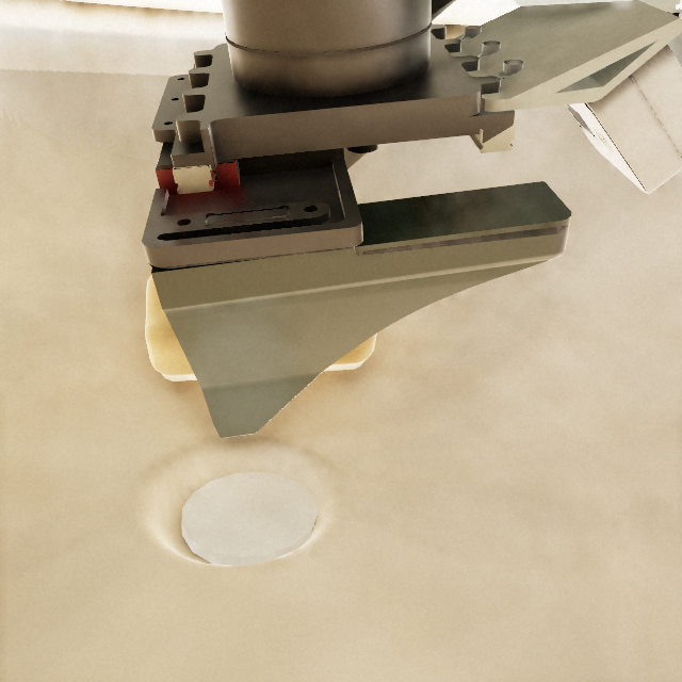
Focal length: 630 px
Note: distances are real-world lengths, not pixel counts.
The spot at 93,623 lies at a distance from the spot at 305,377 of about 85 mm.
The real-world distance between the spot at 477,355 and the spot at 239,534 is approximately 118 mm.
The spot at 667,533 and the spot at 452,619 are 58 mm apart.
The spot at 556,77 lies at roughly 158 mm from the camera.
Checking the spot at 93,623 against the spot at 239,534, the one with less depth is the spot at 93,623.
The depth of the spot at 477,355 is 250 mm.
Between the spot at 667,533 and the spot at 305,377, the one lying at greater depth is the spot at 305,377.
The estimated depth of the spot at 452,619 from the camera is 145 mm.
